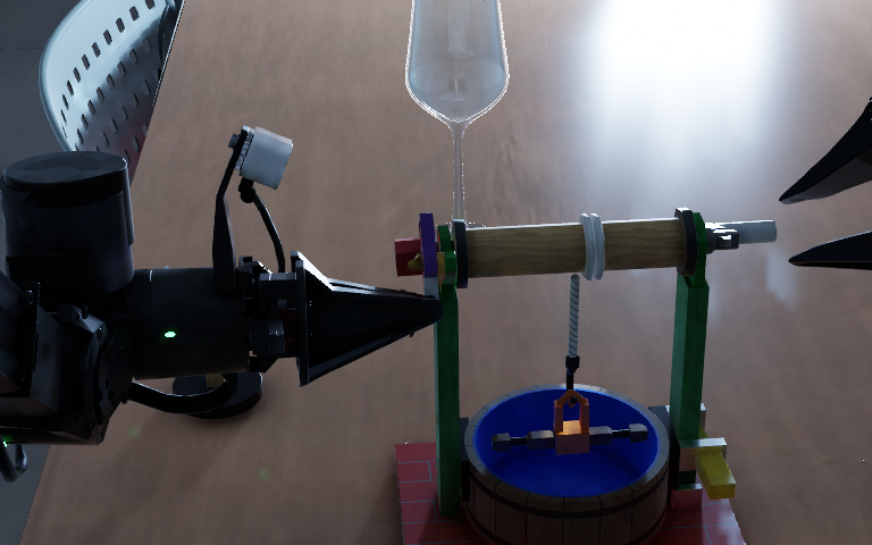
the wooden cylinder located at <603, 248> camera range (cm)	87.4
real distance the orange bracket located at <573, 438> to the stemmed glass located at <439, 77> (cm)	33.6
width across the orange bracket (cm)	2.1
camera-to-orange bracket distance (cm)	93.1
